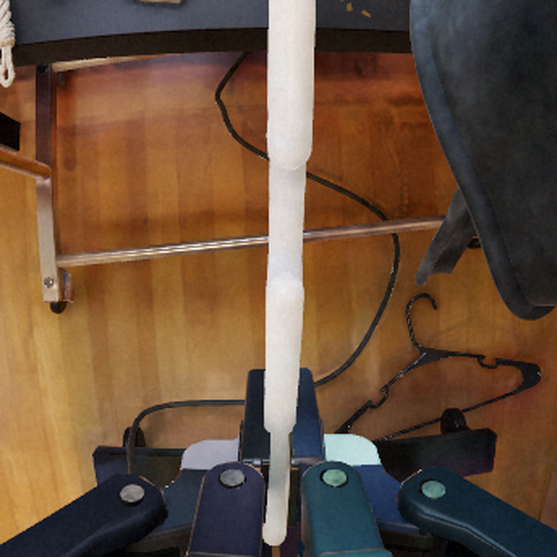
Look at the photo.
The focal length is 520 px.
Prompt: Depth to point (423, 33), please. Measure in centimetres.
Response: 9.6

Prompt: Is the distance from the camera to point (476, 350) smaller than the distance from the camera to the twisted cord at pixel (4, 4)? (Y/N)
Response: N

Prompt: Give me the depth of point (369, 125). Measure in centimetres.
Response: 80.9

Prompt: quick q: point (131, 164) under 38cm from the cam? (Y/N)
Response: N

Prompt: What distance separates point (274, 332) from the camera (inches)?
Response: 3.7

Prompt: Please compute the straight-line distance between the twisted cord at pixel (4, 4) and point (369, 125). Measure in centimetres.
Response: 61.0

